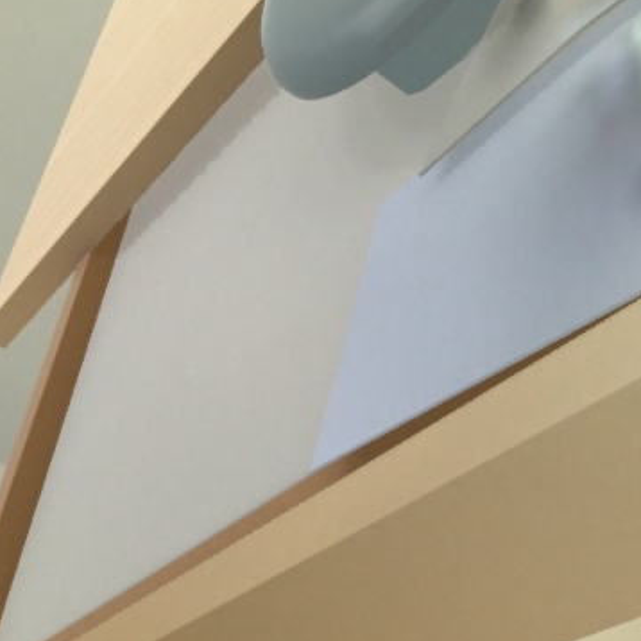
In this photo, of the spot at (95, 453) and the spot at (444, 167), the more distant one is the spot at (95, 453).
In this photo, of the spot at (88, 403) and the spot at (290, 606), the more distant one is the spot at (88, 403).
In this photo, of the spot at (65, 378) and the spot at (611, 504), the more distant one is the spot at (65, 378).
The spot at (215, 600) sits 27.4 centimetres from the camera.
